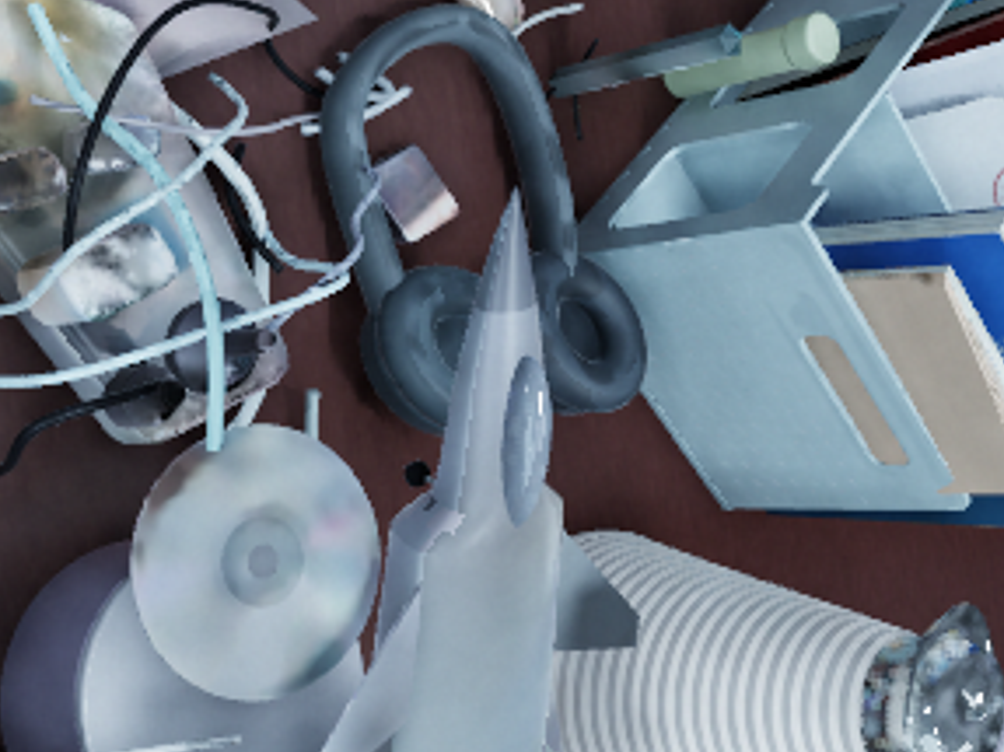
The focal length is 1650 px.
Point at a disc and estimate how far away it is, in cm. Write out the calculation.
Pixel: (313, 494)
Edge pixels: (255, 424), (255, 698)
Apparent size = 698 − 424 = 274 px
Actual size ≈ 11.7 cm
Depth = focal length × actual size / apparent size = 1650 × 11.7 / 274 = 70.5 cm
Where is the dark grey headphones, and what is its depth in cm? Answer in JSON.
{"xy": [613, 351], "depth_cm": 89.4}
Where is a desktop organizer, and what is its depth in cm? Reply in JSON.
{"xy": [715, 288], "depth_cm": 87.7}
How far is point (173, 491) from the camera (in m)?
0.679
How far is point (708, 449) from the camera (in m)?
0.991
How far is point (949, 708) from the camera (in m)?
0.759
